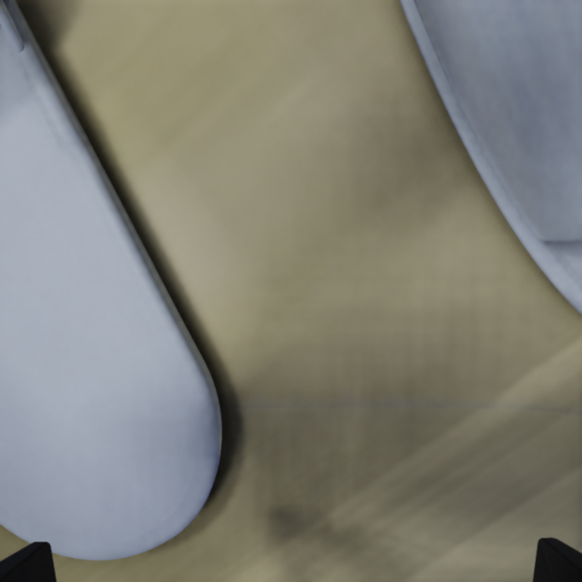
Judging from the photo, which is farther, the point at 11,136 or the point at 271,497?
the point at 271,497

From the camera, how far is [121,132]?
0.158 meters

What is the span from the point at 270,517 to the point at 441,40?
13.8 cm

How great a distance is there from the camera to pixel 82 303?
15.5cm

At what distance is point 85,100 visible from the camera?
0.516ft

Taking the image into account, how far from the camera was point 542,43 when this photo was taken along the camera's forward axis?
0.364 ft

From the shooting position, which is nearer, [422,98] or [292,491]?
[422,98]

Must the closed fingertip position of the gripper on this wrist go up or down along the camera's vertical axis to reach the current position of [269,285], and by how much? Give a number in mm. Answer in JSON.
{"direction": "up", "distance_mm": 53}

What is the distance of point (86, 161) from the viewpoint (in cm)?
14.9

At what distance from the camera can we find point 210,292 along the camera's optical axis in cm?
16.4

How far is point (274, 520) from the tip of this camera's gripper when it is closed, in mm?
69

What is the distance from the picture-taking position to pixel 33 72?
0.475 ft

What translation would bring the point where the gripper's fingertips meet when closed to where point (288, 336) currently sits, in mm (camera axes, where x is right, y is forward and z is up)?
(-1, 56, 39)

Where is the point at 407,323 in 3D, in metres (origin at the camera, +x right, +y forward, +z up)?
(0.032, 0.161, -0.009)

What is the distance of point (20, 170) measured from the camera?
0.151m

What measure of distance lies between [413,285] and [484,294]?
19 millimetres

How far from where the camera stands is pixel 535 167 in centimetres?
12.5

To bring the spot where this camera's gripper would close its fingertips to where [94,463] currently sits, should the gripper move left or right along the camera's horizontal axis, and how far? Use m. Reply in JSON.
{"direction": "left", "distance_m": 0.056}

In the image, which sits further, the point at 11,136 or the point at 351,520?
the point at 351,520

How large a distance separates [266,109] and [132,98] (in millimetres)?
36

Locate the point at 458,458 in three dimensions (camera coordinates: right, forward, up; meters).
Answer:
(0.048, 0.167, -0.048)

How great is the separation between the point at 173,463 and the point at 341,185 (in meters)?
0.090

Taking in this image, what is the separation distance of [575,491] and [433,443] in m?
0.042

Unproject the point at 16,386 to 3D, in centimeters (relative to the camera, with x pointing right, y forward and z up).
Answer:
(-7.6, 16.1, -2.6)

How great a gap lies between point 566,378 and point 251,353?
0.088 metres
